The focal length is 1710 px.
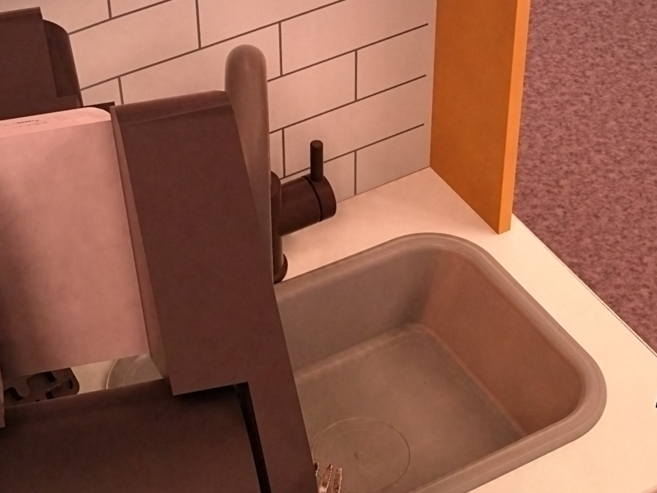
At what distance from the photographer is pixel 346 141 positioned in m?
1.027

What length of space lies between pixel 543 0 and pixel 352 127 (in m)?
1.378

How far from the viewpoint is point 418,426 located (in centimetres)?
100.4

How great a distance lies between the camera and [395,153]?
3.467 ft

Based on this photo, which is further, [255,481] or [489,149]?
[489,149]

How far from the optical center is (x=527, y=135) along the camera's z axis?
6.978ft

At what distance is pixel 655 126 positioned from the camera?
213.9 centimetres

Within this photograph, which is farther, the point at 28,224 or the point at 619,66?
the point at 619,66

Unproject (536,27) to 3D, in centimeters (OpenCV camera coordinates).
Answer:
(28.0, -29.5, 229.9)

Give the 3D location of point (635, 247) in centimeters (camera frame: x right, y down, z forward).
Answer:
(35.4, 0.2, 197.3)

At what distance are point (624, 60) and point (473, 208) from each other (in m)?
1.251

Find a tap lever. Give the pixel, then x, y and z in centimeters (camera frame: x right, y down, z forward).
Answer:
[326, 204], at (-0.1, -2.4, 98.9)

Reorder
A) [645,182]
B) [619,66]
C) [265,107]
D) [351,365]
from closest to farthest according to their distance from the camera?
[265,107] → [351,365] → [645,182] → [619,66]

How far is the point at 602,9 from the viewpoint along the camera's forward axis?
7.644ft

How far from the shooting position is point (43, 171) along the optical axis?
1.305 feet

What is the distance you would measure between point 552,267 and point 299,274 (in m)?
0.149

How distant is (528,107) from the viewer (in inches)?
85.42

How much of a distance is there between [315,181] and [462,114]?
101 mm
